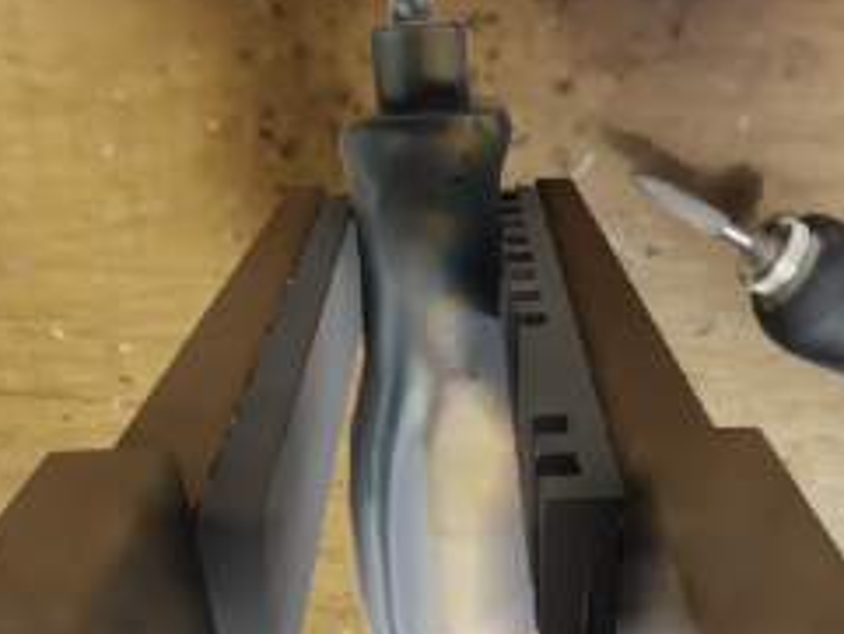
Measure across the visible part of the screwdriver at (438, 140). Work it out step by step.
Real size ≈ 1.5 cm
Opposite edges: (339, 145), (510, 137)
Size in pixels = sqrt((510 - 339)^2 + (145 - 137)^2) = 171 px
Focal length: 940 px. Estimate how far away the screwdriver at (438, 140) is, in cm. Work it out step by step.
Distance = focal length * real size / size in pixels = 940 * 1.5 / 171 = 8.2 cm
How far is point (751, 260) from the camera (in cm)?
14.2
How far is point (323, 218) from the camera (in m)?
0.083
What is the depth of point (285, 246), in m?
0.075
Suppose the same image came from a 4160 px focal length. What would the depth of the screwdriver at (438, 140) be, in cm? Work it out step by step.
Distance = focal length * real size / size in pixels = 4160 * 1.5 / 171 = 36.5 cm
